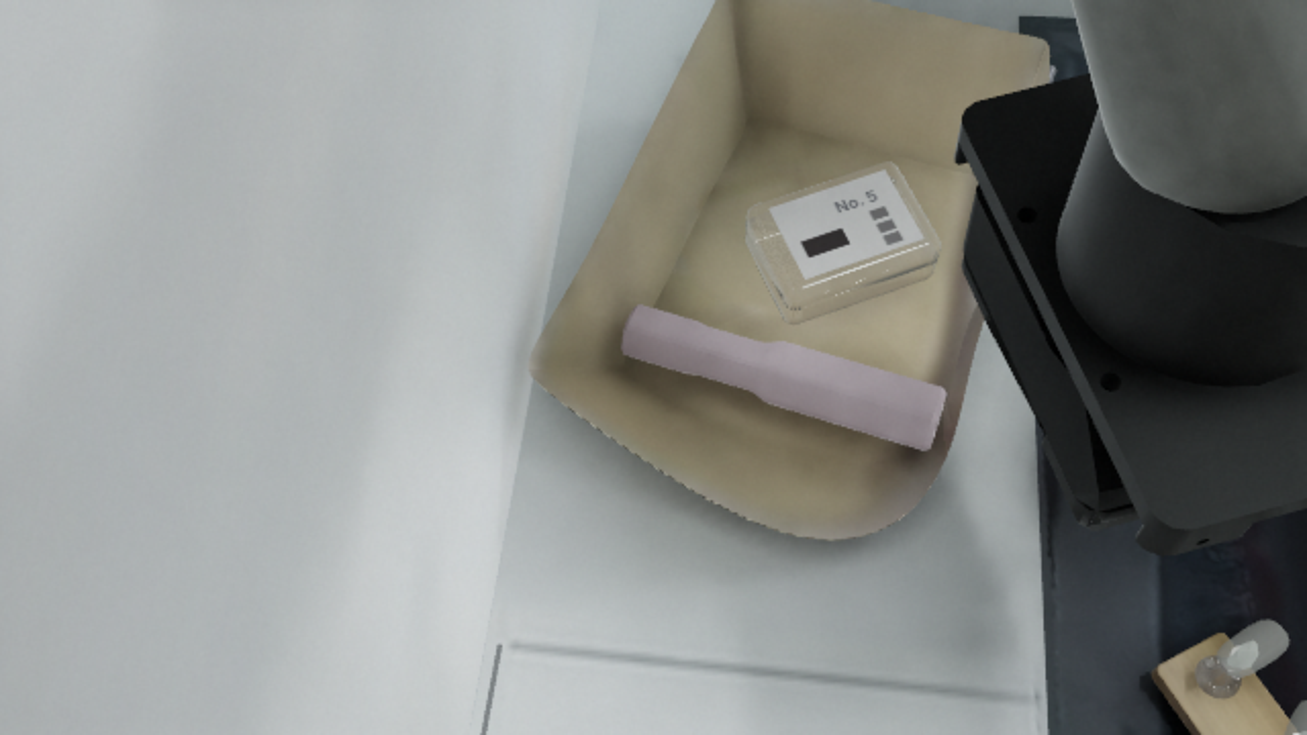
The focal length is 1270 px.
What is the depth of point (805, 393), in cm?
39.8
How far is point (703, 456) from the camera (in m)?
0.40
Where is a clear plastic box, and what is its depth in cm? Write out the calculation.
Pixel: (795, 252)
Edges: (759, 270), (924, 213)
Size in the image = √((924 - 759)² + (270 - 213)²) = 175 px
Real size ≈ 5.8 cm
Distance from the camera = focal length × real size / size in the image = 1270 × 5.8 / 175 = 42.1 cm
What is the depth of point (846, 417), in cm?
39.7
